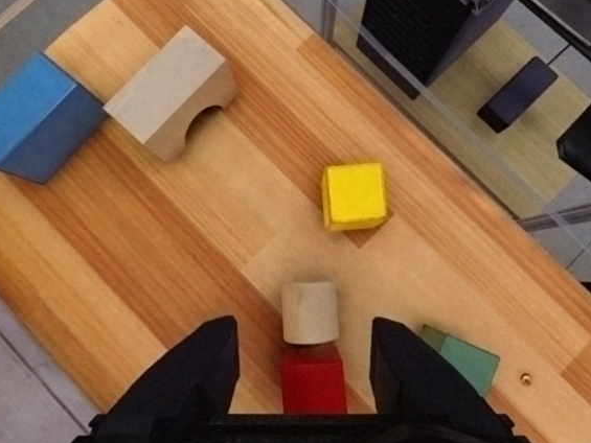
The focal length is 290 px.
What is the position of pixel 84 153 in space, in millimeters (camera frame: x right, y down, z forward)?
(-127, -40, 187)

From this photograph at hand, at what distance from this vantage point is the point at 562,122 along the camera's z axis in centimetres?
56.4

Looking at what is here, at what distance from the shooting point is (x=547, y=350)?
0.516ft

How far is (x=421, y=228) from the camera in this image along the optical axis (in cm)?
17.2

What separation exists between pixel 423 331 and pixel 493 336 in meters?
0.043

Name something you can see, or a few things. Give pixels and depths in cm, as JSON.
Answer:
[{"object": "yellow cube", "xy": [362, 190], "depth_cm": 14.6}, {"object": "natural wood arch block", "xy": [172, 102], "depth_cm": 15.9}, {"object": "blue block", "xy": [45, 123], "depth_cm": 16.2}, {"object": "natural wood cylinder", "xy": [315, 323], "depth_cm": 13.7}]

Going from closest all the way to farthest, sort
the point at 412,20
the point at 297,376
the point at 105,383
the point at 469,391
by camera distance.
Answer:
the point at 469,391 < the point at 297,376 < the point at 105,383 < the point at 412,20

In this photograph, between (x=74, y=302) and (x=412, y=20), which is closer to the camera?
(x=74, y=302)

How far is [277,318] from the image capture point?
6.54 inches

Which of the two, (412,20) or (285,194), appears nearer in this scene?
(285,194)

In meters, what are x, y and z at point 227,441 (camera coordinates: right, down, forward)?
(-0.015, 0.048, 0.060)

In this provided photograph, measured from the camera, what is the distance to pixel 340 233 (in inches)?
6.83

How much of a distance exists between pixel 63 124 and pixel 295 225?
13.8 cm

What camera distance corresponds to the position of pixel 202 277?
17.2 centimetres

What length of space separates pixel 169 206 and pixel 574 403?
0.262 meters

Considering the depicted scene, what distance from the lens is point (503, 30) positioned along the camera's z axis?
0.601 metres

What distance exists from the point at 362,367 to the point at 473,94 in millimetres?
619

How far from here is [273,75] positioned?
192 mm
